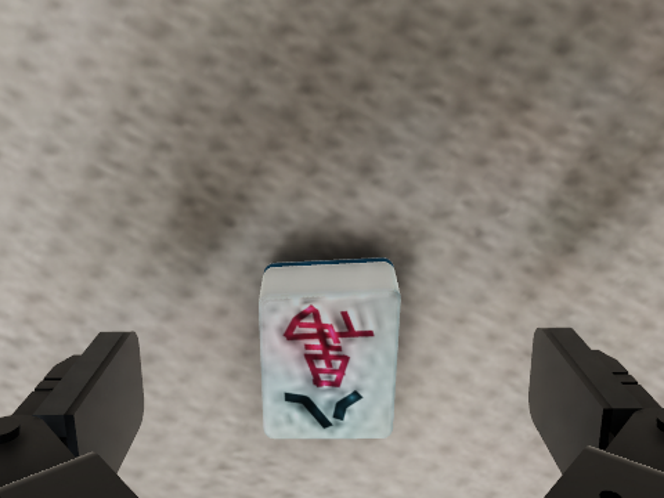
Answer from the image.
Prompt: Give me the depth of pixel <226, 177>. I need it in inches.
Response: 6.6 in

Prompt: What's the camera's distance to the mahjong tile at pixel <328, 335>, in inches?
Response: 6.4 in

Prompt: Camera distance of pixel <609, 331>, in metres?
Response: 0.188 m

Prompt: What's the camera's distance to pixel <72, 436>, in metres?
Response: 0.109 m

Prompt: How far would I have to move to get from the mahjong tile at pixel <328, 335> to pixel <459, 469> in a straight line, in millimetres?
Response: 78 mm

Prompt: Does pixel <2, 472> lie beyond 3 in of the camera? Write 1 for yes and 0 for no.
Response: 1

